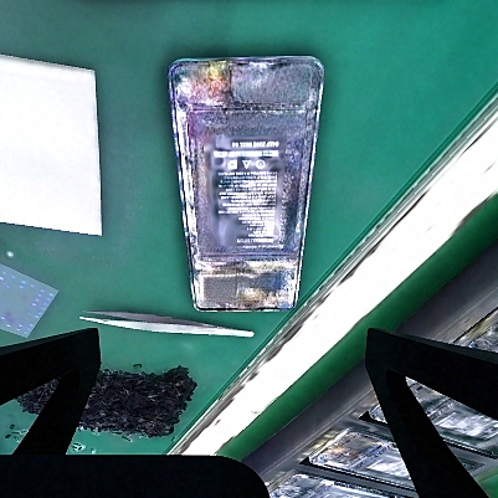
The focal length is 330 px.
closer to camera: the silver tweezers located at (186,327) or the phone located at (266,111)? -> The phone.
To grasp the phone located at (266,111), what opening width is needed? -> Approx. 0.075 m.
